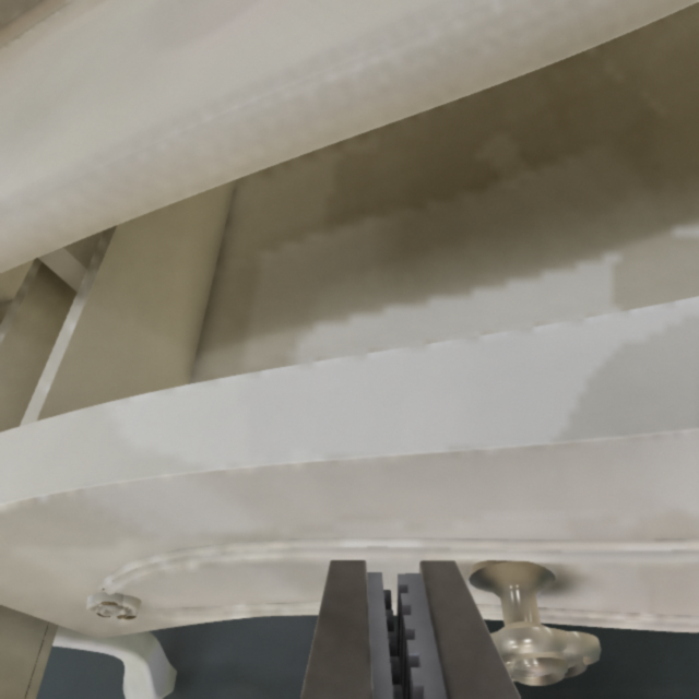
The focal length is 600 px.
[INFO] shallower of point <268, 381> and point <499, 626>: point <268, 381>
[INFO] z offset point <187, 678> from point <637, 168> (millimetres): 627
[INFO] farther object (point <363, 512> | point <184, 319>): point <184, 319>
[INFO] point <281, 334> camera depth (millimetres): 335
